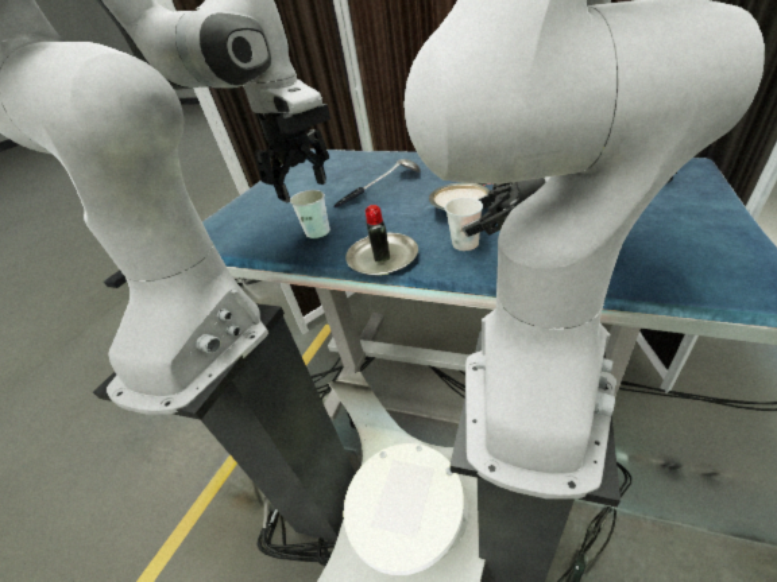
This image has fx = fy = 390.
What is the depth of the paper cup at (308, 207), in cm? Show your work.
Physical size: about 10.4 cm
Edges: (306, 190), (313, 238)
Size in pixels = sqrt((313 - 306)^2 + (238 - 190)^2) = 49 px
Distance = focal length * physical size / size in pixels = 390 * 10.4 / 49 = 82.8 cm
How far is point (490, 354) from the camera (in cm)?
42.5
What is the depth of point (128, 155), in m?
0.363
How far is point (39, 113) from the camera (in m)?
0.337
